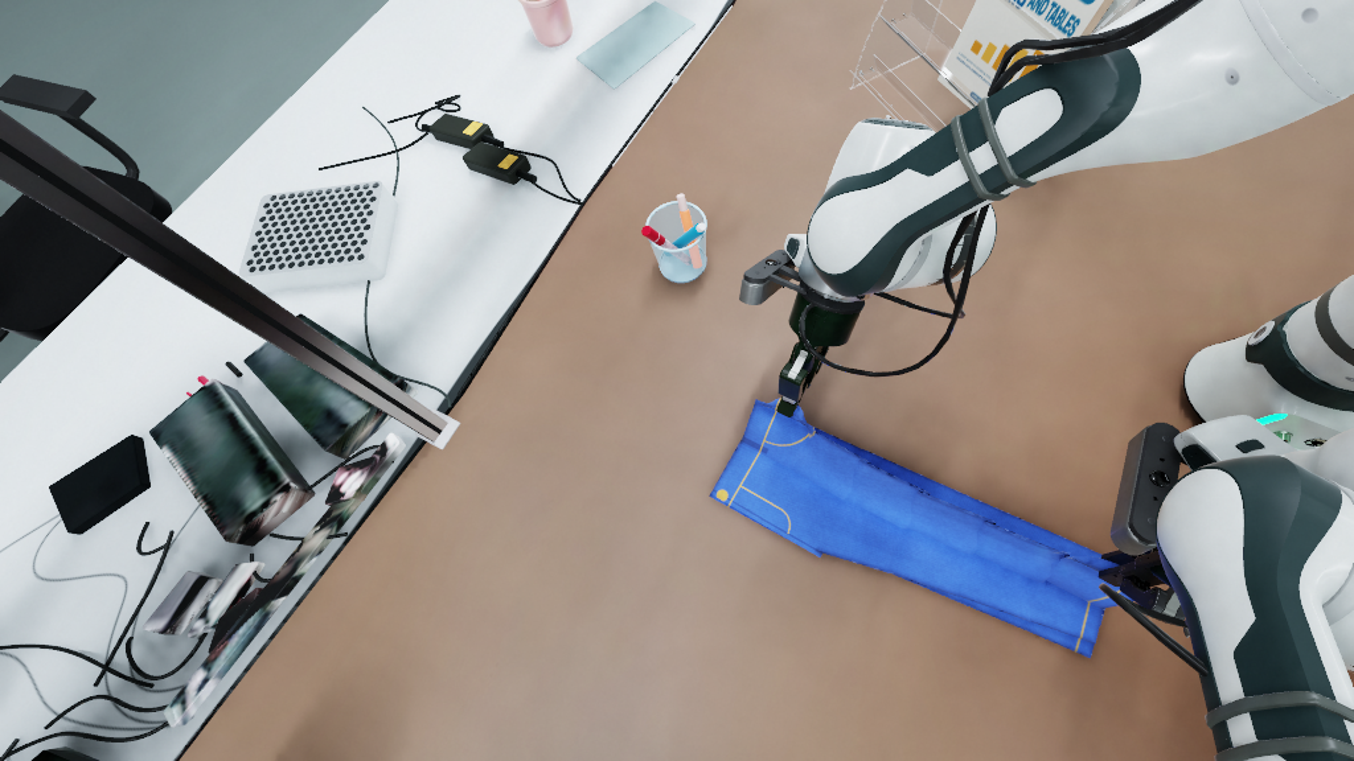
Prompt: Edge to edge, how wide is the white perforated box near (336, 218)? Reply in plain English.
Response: The real width of the white perforated box near (336, 218) is about 248 millimetres.

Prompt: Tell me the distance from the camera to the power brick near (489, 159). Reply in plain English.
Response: Along the camera's viewing axis, the power brick near (489, 159) is 1088 millimetres out.

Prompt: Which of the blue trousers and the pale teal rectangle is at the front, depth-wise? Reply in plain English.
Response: Checking the blue trousers against the pale teal rectangle, the one with less depth is the blue trousers.

